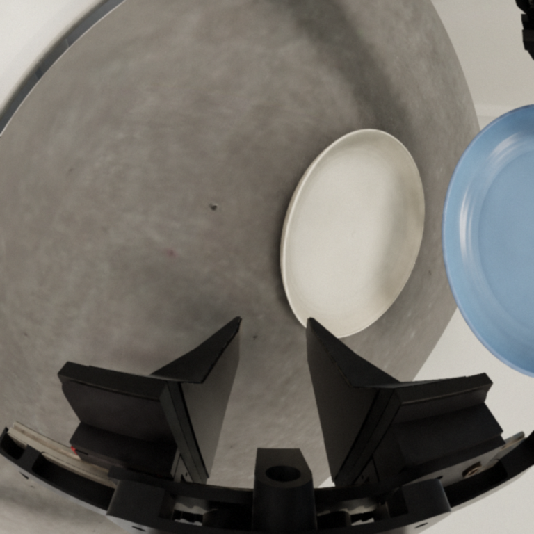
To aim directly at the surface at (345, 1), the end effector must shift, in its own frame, up.
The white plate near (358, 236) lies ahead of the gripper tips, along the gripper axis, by 13.9 cm.
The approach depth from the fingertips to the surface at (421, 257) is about 22.5 cm.
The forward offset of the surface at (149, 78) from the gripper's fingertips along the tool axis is 5.0 cm.
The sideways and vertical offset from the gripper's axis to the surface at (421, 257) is 21.9 cm to the right and 4.1 cm down.
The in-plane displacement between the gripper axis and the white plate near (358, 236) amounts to 8.4 cm to the right and 1.0 cm up.
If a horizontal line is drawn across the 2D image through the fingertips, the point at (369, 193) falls above it.
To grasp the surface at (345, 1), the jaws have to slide right.
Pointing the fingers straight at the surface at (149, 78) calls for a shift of 7.7 cm to the left and 13.6 cm up.
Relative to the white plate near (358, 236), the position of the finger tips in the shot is lower.
